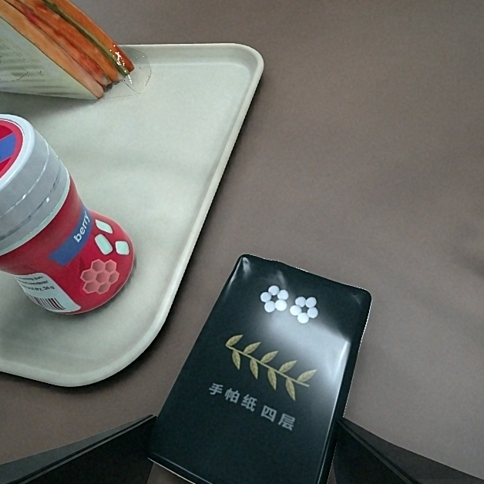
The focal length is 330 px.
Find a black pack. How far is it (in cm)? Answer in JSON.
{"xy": [250, 402], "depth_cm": 10.5}
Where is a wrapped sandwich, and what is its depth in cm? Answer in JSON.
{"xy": [31, 52], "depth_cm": 23.8}
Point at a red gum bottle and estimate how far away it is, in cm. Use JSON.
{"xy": [83, 244], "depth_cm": 14.8}
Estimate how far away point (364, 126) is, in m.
0.223
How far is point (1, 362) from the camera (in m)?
0.151
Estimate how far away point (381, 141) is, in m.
0.213
